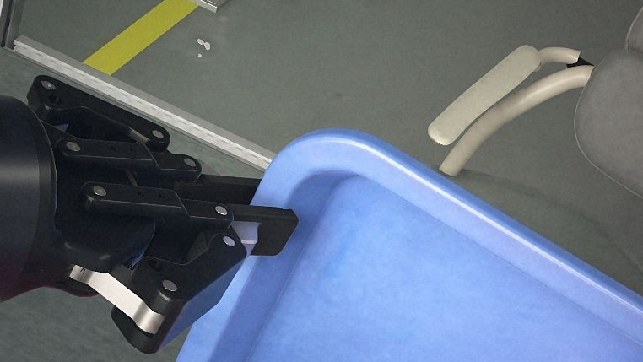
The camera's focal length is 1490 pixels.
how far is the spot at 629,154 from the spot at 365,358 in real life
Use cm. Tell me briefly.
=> Roughly 91.7 cm.
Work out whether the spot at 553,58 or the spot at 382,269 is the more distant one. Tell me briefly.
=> That's the spot at 553,58.
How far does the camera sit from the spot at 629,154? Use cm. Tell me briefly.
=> Its depth is about 151.2 cm.
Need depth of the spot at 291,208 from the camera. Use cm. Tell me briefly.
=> Estimated at 60.7 cm.
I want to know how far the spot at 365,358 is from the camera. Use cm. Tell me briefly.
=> The depth is 64.9 cm.
